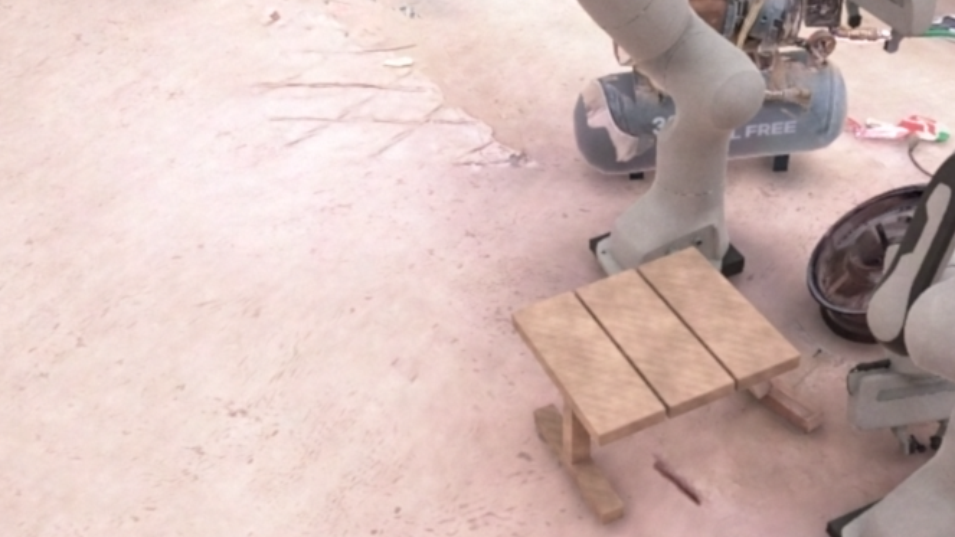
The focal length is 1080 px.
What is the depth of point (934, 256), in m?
1.261
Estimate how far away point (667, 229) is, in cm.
173.8
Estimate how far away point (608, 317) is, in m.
1.449
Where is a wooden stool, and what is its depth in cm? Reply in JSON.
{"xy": [695, 341], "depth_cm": 139.8}
